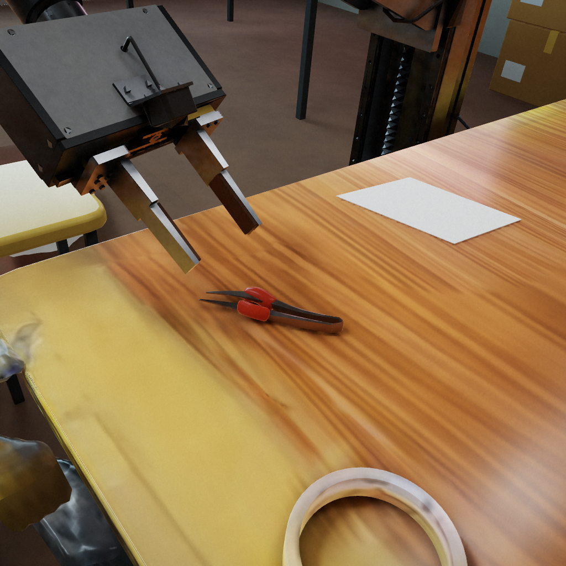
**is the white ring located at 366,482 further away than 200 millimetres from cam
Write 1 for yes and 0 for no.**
1

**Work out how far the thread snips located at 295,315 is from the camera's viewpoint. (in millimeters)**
398

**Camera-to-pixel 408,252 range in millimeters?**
485

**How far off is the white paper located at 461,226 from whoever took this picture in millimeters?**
527

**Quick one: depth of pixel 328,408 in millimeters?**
337

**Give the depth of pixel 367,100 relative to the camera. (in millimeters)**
847

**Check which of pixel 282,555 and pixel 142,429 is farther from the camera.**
pixel 142,429

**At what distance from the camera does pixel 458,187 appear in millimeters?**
599

